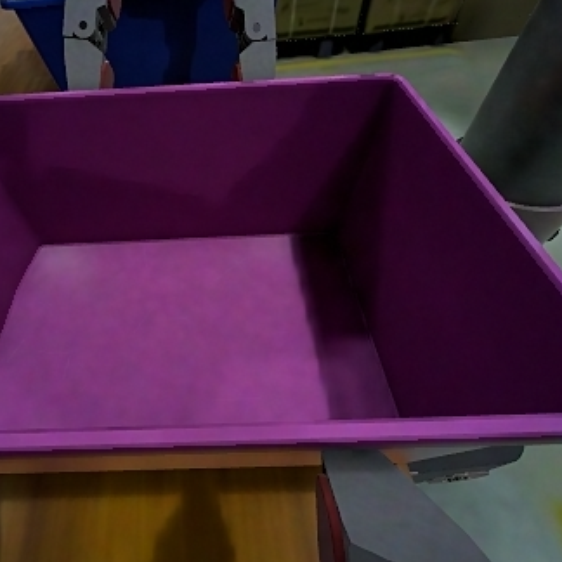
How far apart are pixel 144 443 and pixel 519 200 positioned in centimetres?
51.0

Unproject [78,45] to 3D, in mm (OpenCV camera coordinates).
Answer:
(-140, -162, 208)

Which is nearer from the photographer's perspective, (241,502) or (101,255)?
(241,502)

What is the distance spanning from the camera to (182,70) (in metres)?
0.437

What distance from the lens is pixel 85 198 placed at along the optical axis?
10.44 inches

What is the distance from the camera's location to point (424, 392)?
0.239 metres

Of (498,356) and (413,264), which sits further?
(413,264)

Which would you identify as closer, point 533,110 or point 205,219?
point 205,219

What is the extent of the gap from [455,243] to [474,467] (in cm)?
85.8

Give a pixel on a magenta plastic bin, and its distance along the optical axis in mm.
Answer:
(323, 304), 305 mm

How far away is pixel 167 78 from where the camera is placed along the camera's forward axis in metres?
0.441

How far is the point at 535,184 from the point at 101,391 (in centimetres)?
49.1

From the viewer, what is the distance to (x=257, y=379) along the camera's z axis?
262mm

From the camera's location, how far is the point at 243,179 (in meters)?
0.285

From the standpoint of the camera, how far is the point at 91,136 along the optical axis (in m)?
0.227

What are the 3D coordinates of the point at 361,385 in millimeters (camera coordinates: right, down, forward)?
(44, 66, 273)

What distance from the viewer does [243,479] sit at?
0.759ft

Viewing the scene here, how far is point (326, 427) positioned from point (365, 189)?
215 millimetres
